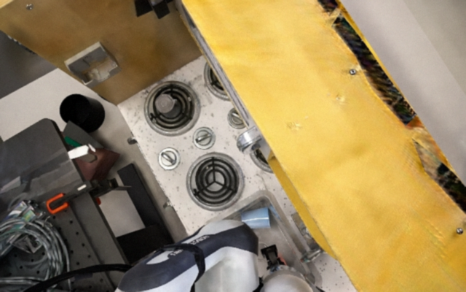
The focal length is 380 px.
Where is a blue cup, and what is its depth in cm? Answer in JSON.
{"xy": [254, 217], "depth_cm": 89.5}
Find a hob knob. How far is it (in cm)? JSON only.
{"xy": [202, 136], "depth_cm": 88.3}
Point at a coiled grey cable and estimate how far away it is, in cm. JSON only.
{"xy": [49, 228], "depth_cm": 72.0}
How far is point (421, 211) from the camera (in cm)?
44.9
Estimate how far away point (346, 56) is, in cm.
47.8
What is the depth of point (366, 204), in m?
0.454
